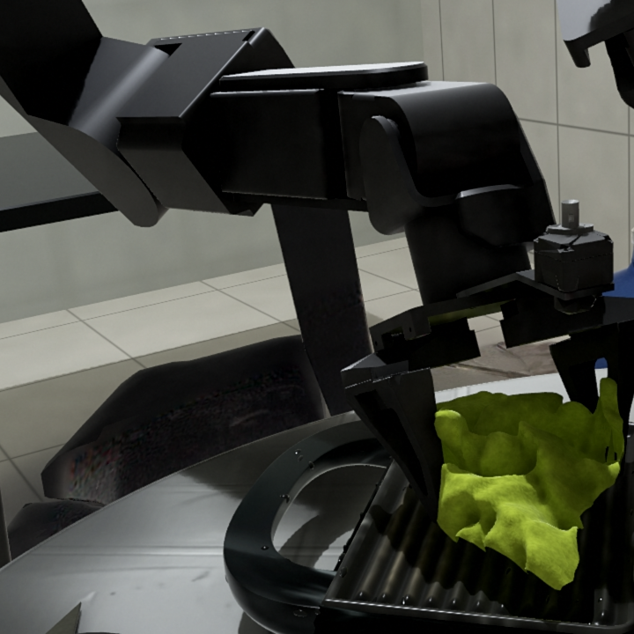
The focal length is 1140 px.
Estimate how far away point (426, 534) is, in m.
0.553
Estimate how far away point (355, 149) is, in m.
0.613
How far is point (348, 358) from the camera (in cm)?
212.1
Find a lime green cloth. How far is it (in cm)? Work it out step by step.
Location: (526, 461)
Edge pixels: (440, 487), (614, 482)
Apparent size = sqrt((614 - 440)**2 + (487 - 482)**2) = 174 px
True size ~ 8.4 cm
Depth = focal length * true size / apparent size = 1140 * 8.4 / 174 = 55.0 cm
